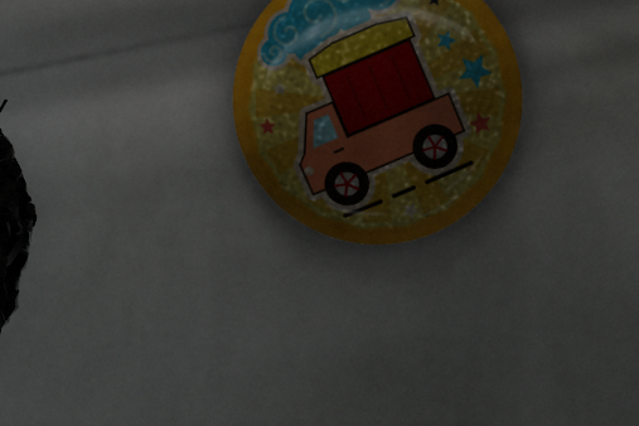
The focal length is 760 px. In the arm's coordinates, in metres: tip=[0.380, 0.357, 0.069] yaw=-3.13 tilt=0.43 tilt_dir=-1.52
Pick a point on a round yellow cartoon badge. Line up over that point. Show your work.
Round yellow cartoon badge: at (327, 71)
Going straight down, the gripper lands at: (361, 147)
Offset right in the picture: about -0.005 m
Offset up in the picture: about 0.011 m
Picture right, in the arm's axes = (cos(yaw), sin(yaw)) = (cos(-3.13), sin(-3.13)) = (-1.000, -0.012)
Picture up, in the arm's axes = (-sin(yaw), cos(yaw)) = (0.012, -1.000)
Move = offset right * picture right + offset up * picture up = -0.005 * (-1.000, -0.012) + 0.011 * (0.012, -1.000) = (0.005, -0.011) m
New position = tip + move = (0.380, 0.357) + (0.005, -0.011) = (0.385, 0.346) m
Length of the move = sqrt(0.005^2 + (-0.011)^2) = 0.012 m
Already lined up (within 0.02 m)? 0.012 < 0.02, so yes
